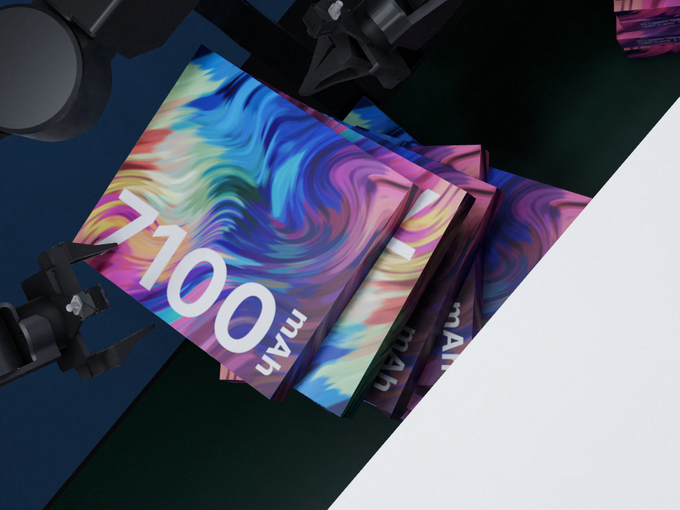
Tell me the distance from the camera to point (120,471). (Unit: m) Approximately 2.20 meters
What's the distance from my viewpoint to the colourful box seen at (671,37)? (Unit: m) Approximately 1.99 meters
Checking: how far is the colourful box seen at (671,37) from point (120,471)? (Unit: m) Approximately 0.87 meters
Point (181,85): more than 4.1 meters from the lens or not? Write 1 for yes and 0 for no. 0
Does point (347,183) fall at a range of less than 3 meters from the camera? Write 1 for yes and 0 for no. 1
